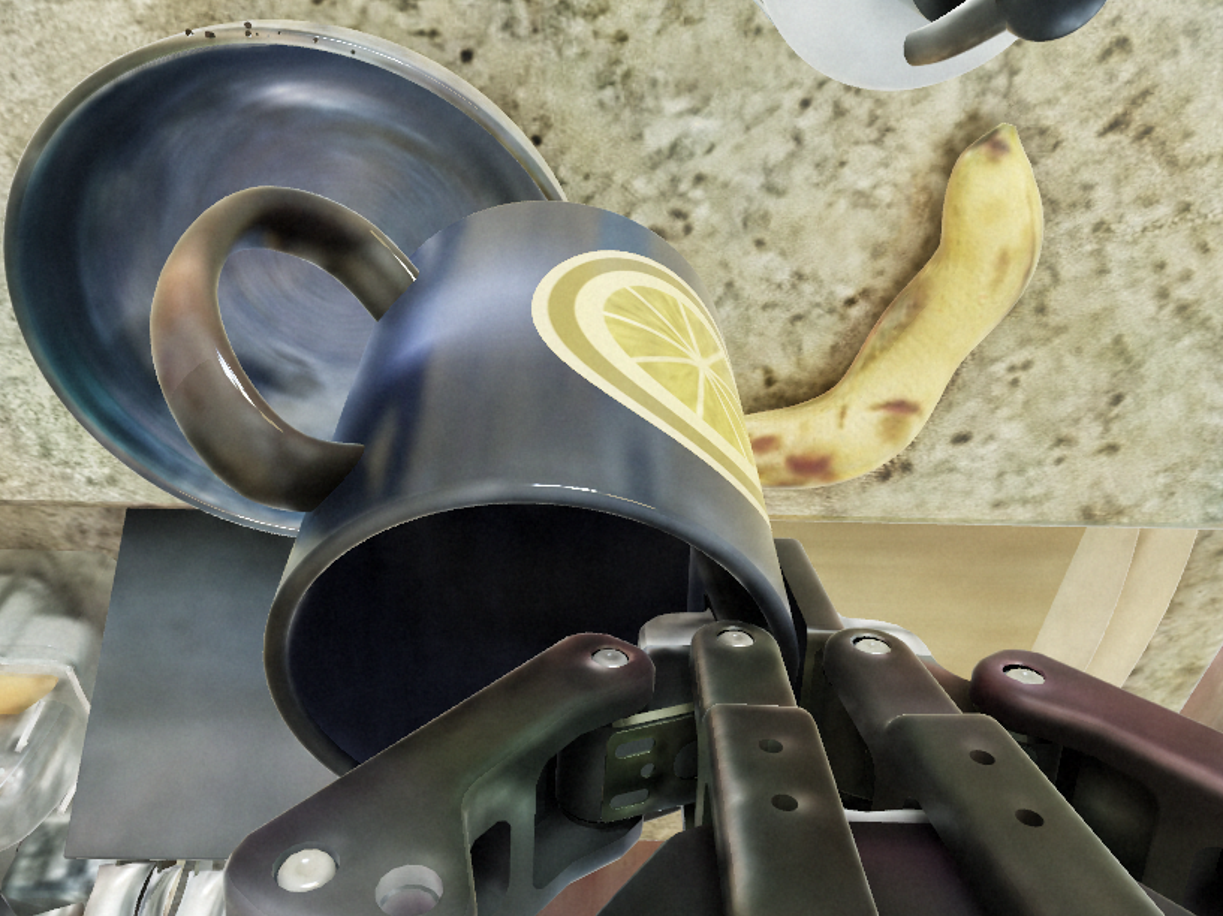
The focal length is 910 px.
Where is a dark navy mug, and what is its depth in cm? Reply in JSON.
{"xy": [466, 530], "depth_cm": 22.1}
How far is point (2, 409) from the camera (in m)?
0.398
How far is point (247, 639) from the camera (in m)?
0.451
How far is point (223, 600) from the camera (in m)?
0.458
